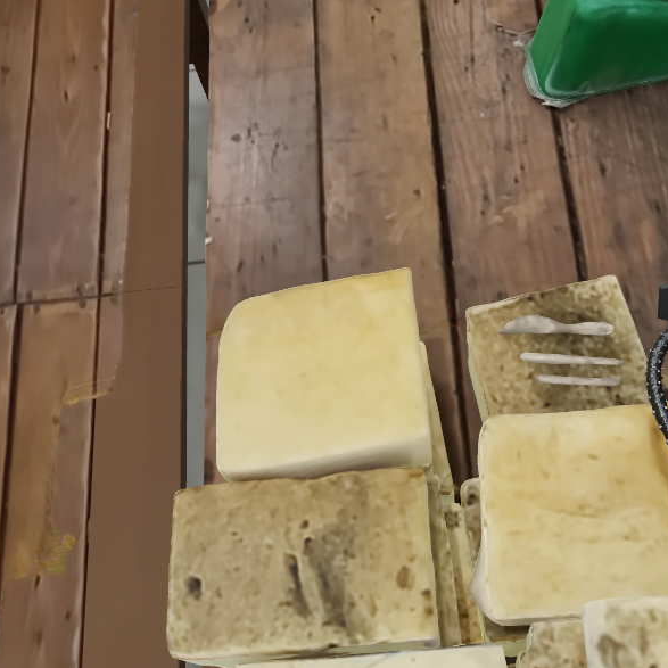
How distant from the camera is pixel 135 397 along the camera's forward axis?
3.464 ft

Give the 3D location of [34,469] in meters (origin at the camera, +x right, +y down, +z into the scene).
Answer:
(-0.317, 0.143, 1.038)

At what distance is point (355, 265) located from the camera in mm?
742

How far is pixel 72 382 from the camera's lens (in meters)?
1.073

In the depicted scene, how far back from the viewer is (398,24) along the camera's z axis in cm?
82.7

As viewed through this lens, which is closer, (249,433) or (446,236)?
(249,433)

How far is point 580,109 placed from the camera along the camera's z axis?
77.1cm

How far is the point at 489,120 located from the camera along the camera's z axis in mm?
778

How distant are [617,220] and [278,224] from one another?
0.851ft

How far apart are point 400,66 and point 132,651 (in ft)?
1.980

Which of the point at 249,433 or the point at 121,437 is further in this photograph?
the point at 121,437

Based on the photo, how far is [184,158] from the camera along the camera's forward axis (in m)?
1.178

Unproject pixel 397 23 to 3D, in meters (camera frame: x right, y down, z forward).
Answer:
(0.054, -0.265, 0.828)

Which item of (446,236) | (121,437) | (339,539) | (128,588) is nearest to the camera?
(339,539)

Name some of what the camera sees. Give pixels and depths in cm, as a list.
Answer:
- thin whitish sticks (554,359): 58.8 cm
- cream foam block (496,365): 59.4 cm
- green tape dispenser (604,57): 73.4 cm

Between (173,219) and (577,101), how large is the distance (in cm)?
53.3

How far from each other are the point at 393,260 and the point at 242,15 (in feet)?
0.915

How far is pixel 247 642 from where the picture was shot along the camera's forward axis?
1.642 ft
